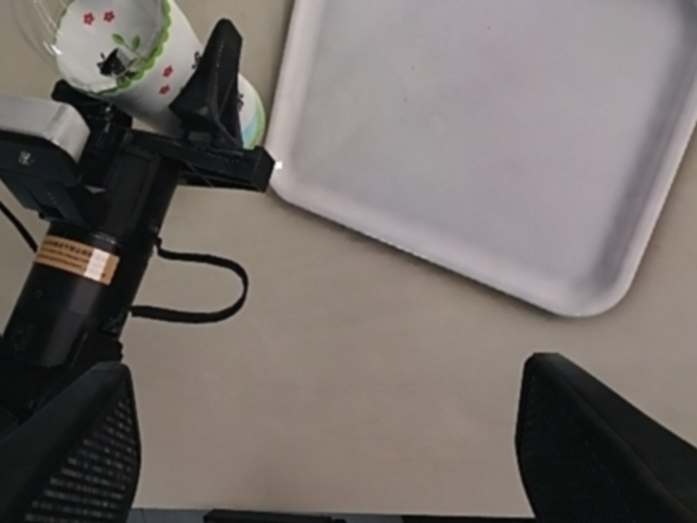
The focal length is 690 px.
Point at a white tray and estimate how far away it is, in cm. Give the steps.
Pixel: (473, 56)
Endpoints: (293, 6), (680, 161)
Apparent span = √((680 − 293)² + (161 − 6)²) = 417 px
True span ≈ 26.1 cm
Depth = focal length × true span / apparent span = 690 × 26.1 / 417 = 43.2 cm
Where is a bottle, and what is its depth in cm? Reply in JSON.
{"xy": [115, 13], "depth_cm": 31.6}
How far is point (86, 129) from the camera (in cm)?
32.2
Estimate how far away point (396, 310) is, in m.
0.477
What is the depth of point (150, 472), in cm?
64.6
